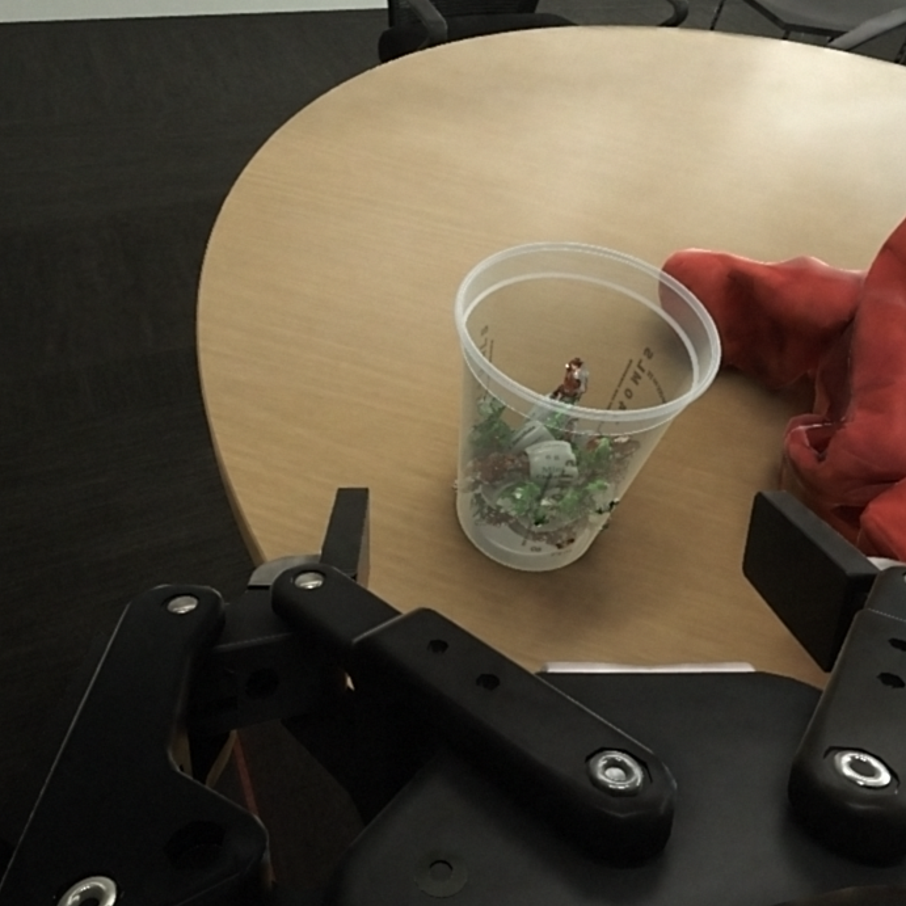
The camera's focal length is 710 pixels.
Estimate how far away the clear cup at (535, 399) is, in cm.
28.8
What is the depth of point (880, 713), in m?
0.081
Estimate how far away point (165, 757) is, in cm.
7.8
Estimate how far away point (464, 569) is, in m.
0.310
